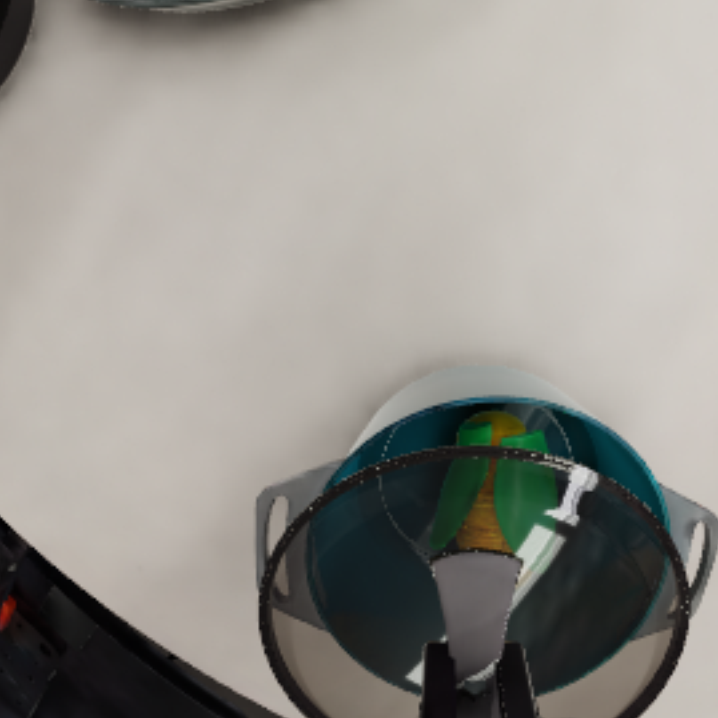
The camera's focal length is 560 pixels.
Relative to the camera, the spot at pixel (134, 524) is deeper than the spot at pixel (412, 257) by 4.3 cm.
The direct distance between the spot at pixel (217, 134) and the spot at pixel (134, 524) works out to 19.5 cm.
The spot at pixel (158, 415) is farther from the camera than the spot at pixel (687, 60) by 6.3 cm.
Measured in 3D, the distance from the spot at pixel (412, 257) to the spot at pixel (158, 415) is 14.0 cm.
The real-world distance between the spot at pixel (225, 487) and the spot at pixel (44, 129) is approximately 20.2 cm.
The spot at pixel (217, 134) has a depth from the camera of 23.2 cm.
The camera sees the spot at pixel (44, 129) at a depth of 24.6 cm.
